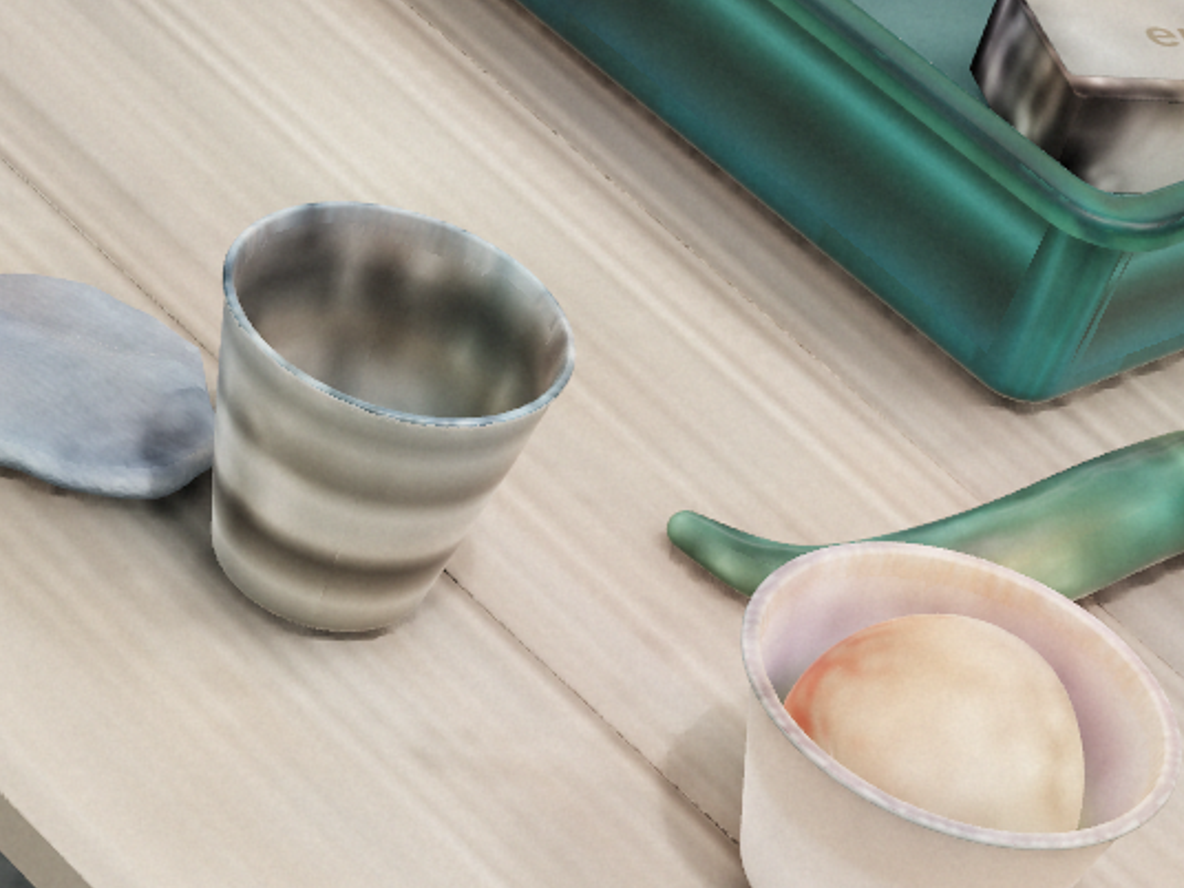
estimated width of the striped container (m): 0.07
